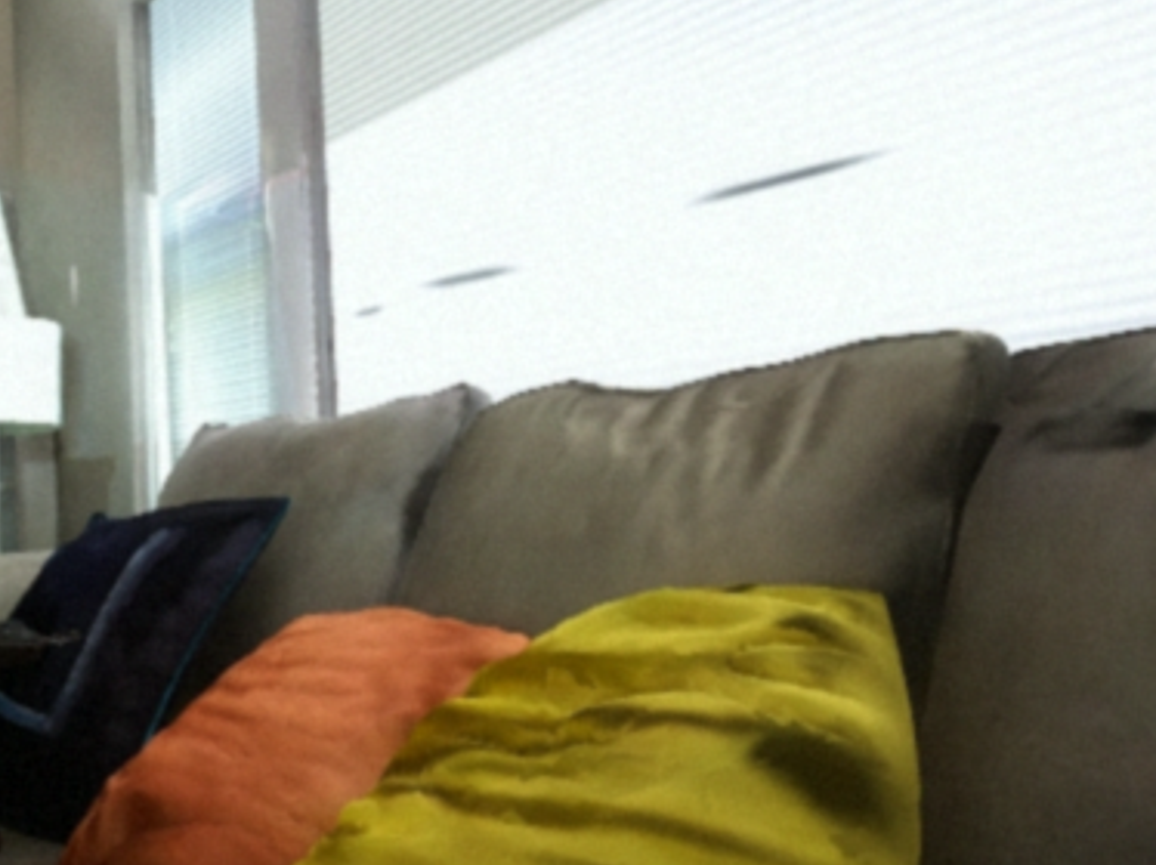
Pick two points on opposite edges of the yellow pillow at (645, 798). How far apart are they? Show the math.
Real size ~ 35.4 cm
Edges: (334, 828), (917, 772)
Size in pixels = sqrt((917 - 334)**2 + (828 - 772)**2) = 586 px
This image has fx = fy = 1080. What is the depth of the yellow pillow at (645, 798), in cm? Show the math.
Distance from the camera = focal length * real size / size in pixels = 1080 * 35.4 / 586 = 65.2 cm
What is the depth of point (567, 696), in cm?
69.6
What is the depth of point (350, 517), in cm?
121.9
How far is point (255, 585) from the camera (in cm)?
125.8
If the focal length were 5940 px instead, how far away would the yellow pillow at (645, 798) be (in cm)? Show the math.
Distance from the camera = focal length * real size / size in pixels = 5940 * 35.4 / 586 = 358.8 cm
